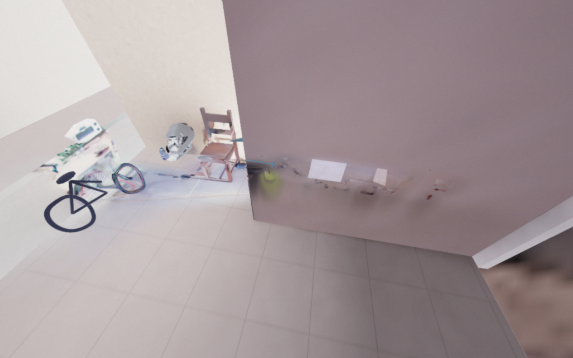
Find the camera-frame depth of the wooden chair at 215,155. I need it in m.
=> 2.73m.
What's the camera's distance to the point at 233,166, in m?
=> 2.97m.
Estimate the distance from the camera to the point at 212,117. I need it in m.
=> 2.67m.
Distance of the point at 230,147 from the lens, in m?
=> 2.87m.
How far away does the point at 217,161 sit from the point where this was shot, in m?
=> 2.72m.
